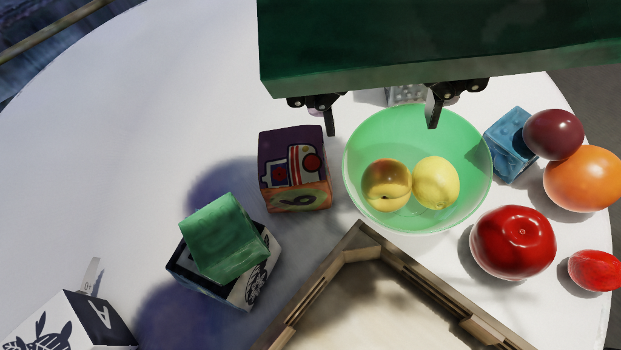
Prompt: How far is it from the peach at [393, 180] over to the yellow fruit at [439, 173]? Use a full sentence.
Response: The segment joining the peach at [393, 180] and the yellow fruit at [439, 173] has a length of 5 cm.

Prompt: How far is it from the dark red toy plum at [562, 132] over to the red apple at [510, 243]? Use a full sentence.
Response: The segment joining the dark red toy plum at [562, 132] and the red apple at [510, 243] has a length of 12 cm.

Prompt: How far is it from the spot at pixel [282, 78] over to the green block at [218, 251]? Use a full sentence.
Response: The segment joining the spot at pixel [282, 78] and the green block at [218, 251] has a length of 21 cm.

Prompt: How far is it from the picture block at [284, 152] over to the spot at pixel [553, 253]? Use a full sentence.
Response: The segment joining the picture block at [284, 152] and the spot at pixel [553, 253] has a length of 28 cm.

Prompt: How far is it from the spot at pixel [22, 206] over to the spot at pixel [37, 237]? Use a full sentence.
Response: The segment joining the spot at pixel [22, 206] and the spot at pixel [37, 237] has a length of 7 cm.

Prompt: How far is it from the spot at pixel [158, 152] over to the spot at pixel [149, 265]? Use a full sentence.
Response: The segment joining the spot at pixel [158, 152] and the spot at pixel [149, 265] has a length of 17 cm.

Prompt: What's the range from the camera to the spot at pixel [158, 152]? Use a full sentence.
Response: Relative to the camera, the spot at pixel [158, 152] sits at a depth of 53 cm.

